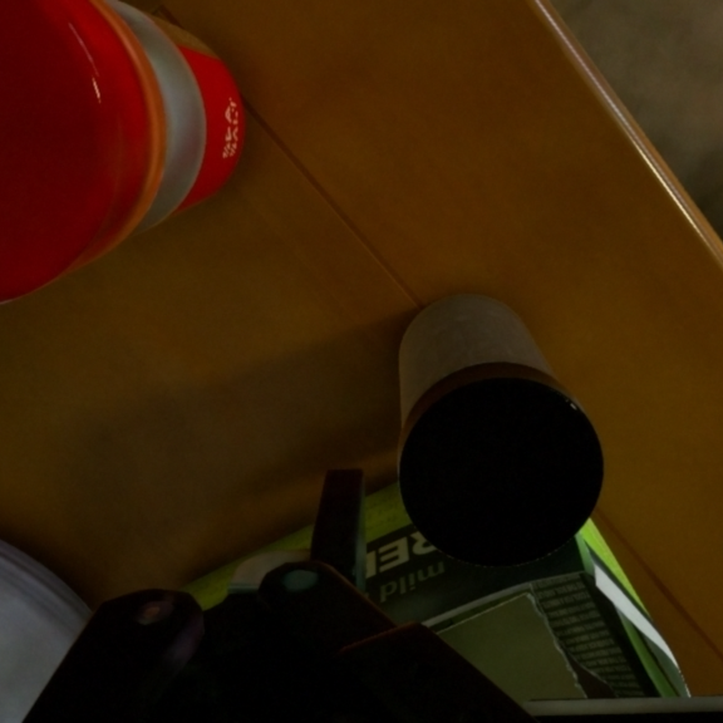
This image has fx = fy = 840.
Aiming the end effector at the point at 594,639 requires, in the camera image, a move down.
The lateral correction needed for the point at 594,639 is to the right.
Straight-line range from the fingertips to the point at 109,488: 0.17 meters.
The along-axis distance from the fingertips to the point at 594,639 works out to 0.02 meters.
